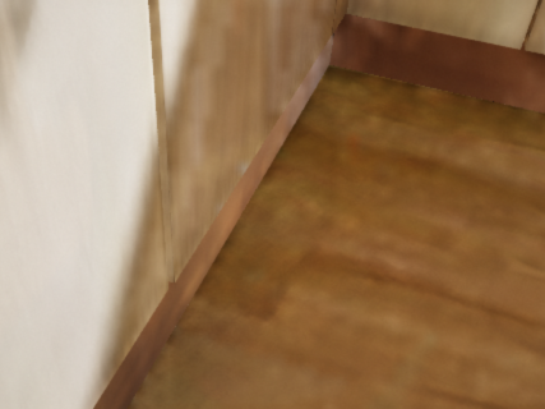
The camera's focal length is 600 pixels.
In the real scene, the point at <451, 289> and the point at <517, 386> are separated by 10.1 centimeters, point to point.
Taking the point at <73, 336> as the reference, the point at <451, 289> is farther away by 25.0 centimeters.
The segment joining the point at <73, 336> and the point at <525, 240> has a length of 45.9 centimeters.
